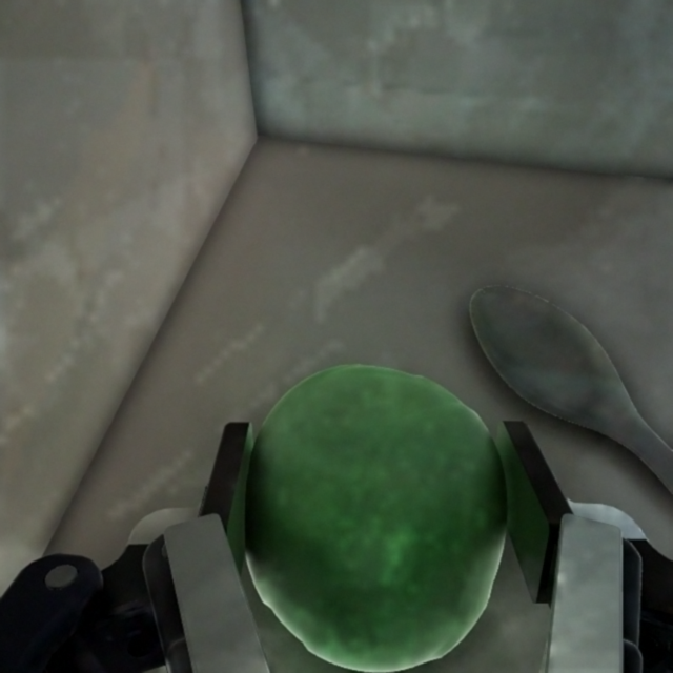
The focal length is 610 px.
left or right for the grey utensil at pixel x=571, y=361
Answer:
right
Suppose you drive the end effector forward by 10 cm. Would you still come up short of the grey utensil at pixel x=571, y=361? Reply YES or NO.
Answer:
NO
